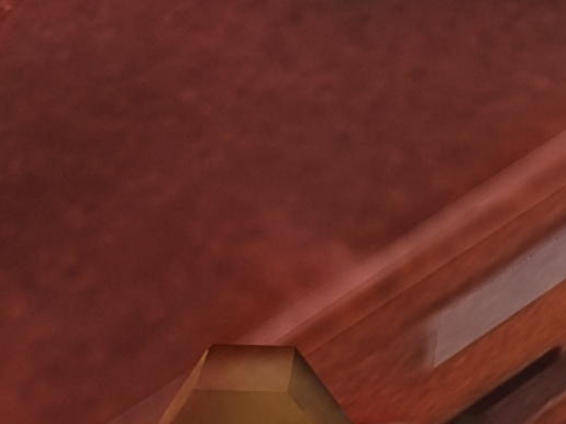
Checking: how far is the surface at (168, 358) from my camera right now (meters)?
0.239
Of the two, the surface at (157, 328) and the surface at (561, 40), which one is farther back?
surface at (561, 40)
Let me know the depth of the surface at (293, 7). Give it in meters.
0.315
Find the real distance, not the image one, between the surface at (361, 4) and the surface at (519, 258). Give it in meters.
0.107
does the surface at (519, 258) sit further than 0.1 metres away from the lens
yes
